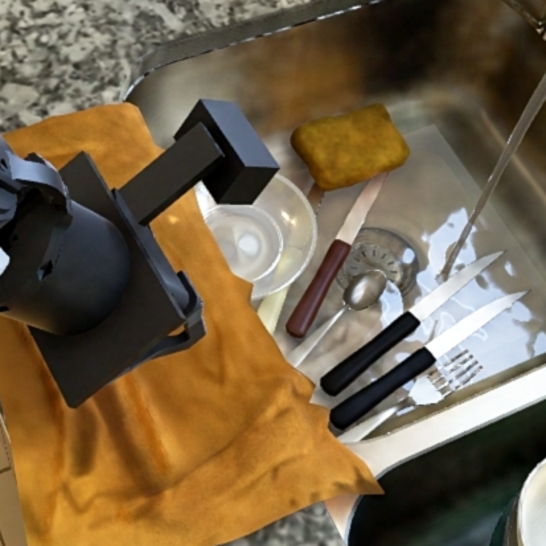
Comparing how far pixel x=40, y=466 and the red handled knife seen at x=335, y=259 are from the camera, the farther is the red handled knife seen at x=335, y=259.
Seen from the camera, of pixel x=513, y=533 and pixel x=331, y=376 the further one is pixel x=331, y=376.
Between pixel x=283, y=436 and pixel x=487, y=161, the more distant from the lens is pixel x=487, y=161.
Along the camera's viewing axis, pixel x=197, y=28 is 0.843 m out.
